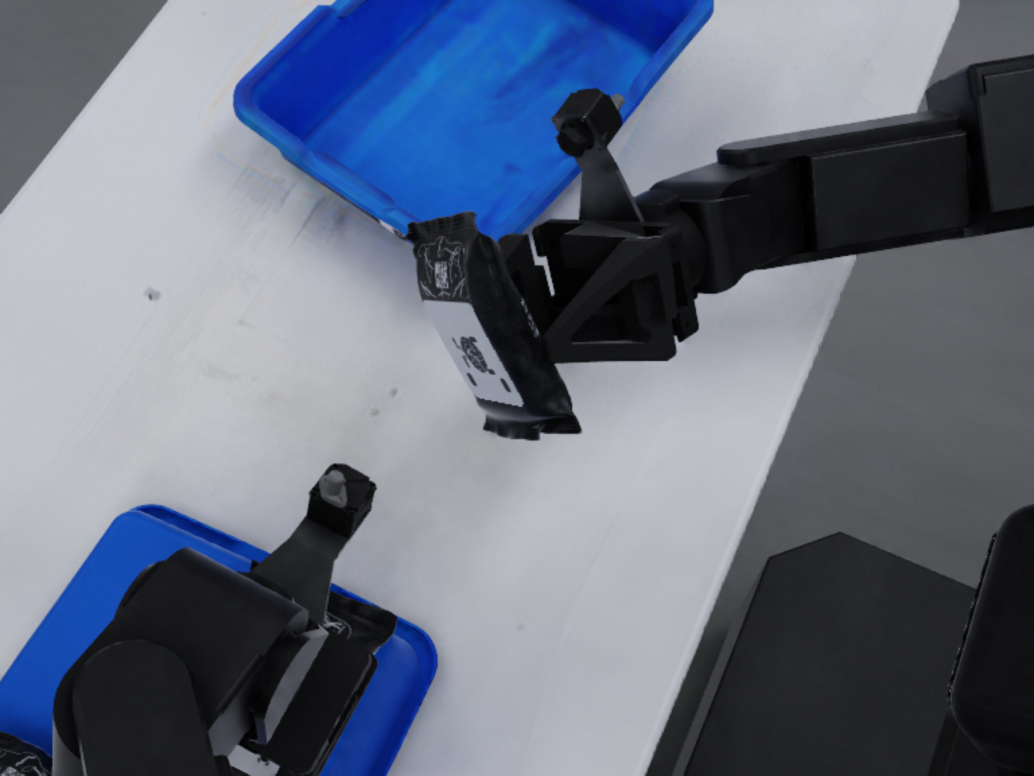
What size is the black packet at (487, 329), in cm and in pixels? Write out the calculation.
True size ~ 12.9 cm
Edges: (434, 218), (539, 439)
Size in pixels = sqrt((539 - 434)**2 + (439 - 218)**2) = 245 px
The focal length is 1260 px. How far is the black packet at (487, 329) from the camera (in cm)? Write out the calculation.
Depth = focal length * true size / size in pixels = 1260 * 12.9 / 245 = 66.3 cm
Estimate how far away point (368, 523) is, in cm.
85.9
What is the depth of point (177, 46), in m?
1.04
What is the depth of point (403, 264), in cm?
95.1
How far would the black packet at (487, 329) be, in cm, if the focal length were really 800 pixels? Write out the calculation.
Depth = focal length * true size / size in pixels = 800 * 12.9 / 245 = 42.1 cm
